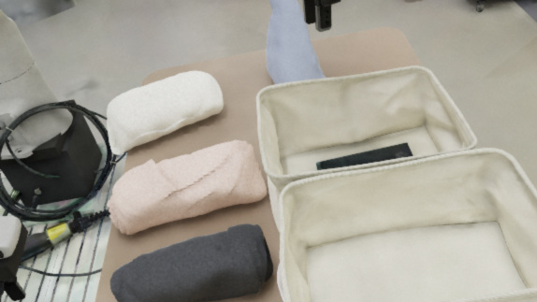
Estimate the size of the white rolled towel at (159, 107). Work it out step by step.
Actual size ≈ 22.0 cm
Endpoints: (107, 129), (217, 83)
Apparent size = √((217 − 107)² + (129 − 83)²) = 119 px
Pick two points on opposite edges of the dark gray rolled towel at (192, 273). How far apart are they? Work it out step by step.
Actual size ≈ 20.5 cm
Endpoints: (115, 296), (269, 252)
Apparent size = √((269 − 115)² + (296 − 252)²) = 160 px
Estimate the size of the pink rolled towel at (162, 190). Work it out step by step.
Actual size ≈ 23.7 cm
Endpoints: (107, 205), (259, 165)
Apparent size = √((259 − 107)² + (205 − 165)²) = 157 px
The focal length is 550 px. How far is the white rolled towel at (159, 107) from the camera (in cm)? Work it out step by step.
Depth = focal length × actual size / apparent size = 550 × 22.0 / 119 = 101.7 cm
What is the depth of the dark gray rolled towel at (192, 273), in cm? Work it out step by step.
Depth = focal length × actual size / apparent size = 550 × 20.5 / 160 = 70.5 cm
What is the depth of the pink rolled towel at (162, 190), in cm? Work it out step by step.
Depth = focal length × actual size / apparent size = 550 × 23.7 / 157 = 83.0 cm
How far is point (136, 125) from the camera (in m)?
0.995
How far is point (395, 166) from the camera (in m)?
0.700
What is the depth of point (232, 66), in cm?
123.0
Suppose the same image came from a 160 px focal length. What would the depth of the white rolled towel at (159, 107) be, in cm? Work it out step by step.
Depth = focal length × actual size / apparent size = 160 × 22.0 / 119 = 29.6 cm
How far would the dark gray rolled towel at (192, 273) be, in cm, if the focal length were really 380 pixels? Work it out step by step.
Depth = focal length × actual size / apparent size = 380 × 20.5 / 160 = 48.7 cm
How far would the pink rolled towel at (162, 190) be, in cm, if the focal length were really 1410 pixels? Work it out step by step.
Depth = focal length × actual size / apparent size = 1410 × 23.7 / 157 = 212.8 cm
